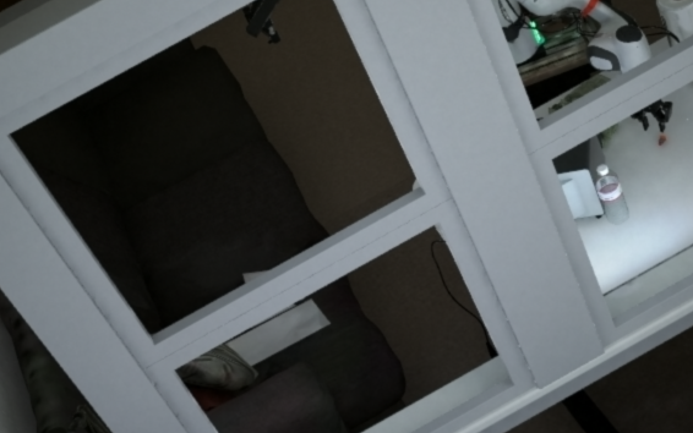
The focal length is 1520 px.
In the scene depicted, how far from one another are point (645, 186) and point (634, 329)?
543 millimetres

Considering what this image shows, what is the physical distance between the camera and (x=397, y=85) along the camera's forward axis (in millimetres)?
3136

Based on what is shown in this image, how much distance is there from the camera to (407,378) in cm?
504.2

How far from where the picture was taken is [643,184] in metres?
4.204

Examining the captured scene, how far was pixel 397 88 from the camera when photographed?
10.305ft

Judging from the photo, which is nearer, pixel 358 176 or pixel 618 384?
pixel 618 384

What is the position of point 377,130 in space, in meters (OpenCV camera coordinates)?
(0.123, -0.341, 6.010)

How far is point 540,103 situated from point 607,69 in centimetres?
70.0

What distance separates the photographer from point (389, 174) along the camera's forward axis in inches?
228.22

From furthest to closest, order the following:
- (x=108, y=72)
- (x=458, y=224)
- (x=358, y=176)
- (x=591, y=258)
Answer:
(x=358, y=176) → (x=591, y=258) → (x=458, y=224) → (x=108, y=72)

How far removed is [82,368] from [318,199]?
265.7 centimetres

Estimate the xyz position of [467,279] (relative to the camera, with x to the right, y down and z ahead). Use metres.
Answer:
(0.279, 0.146, 3.513)

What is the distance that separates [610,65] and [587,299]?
0.744m

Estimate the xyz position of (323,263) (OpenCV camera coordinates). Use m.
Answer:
(-0.050, 0.103, 3.338)

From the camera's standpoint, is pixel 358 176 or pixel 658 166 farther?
pixel 358 176

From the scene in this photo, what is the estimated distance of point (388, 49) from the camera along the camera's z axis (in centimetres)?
306.1

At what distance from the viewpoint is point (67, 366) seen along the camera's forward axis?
323.7 centimetres

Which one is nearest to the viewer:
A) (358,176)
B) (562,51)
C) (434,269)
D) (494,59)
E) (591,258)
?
(494,59)

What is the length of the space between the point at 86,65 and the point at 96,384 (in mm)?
783

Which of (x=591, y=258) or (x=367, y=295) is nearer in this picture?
(x=591, y=258)

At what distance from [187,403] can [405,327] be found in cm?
186.1

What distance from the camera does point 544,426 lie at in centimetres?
469.8

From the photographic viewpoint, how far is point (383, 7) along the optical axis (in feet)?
9.846
